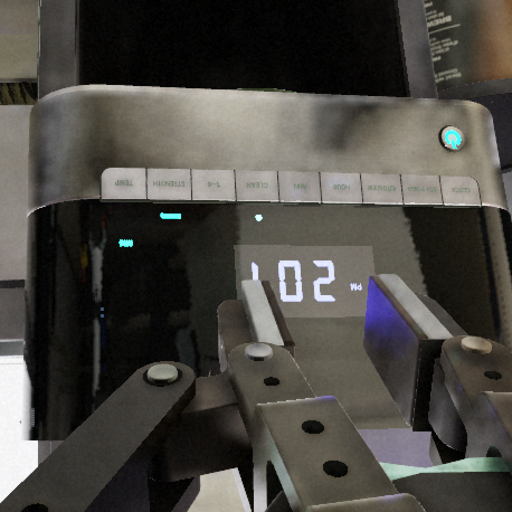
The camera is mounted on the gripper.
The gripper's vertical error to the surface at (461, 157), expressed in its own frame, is 2.1 centimeters up.
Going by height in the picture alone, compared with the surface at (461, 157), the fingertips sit lower.
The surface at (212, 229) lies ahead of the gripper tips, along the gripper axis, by 6.4 centimeters.
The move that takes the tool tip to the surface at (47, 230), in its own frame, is 8.3 centimeters left, 0.1 centimeters up and 6.3 centimeters forward.
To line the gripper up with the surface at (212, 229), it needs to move 2.4 centimeters left.
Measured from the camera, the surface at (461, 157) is 24.8 centimeters away.
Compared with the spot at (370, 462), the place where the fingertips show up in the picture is higher.
